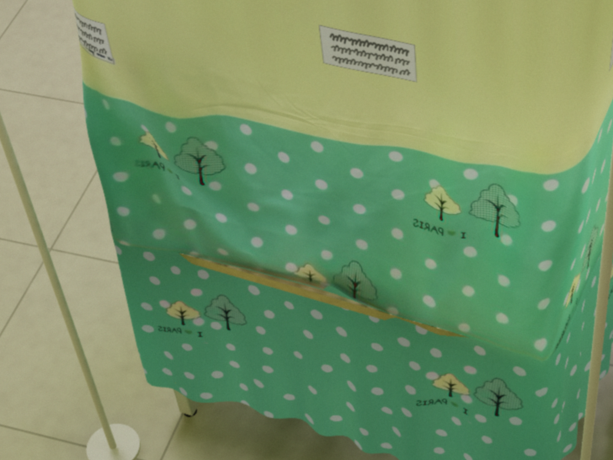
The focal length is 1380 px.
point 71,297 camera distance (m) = 3.94
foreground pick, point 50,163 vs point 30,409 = point 30,409
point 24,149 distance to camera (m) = 4.37
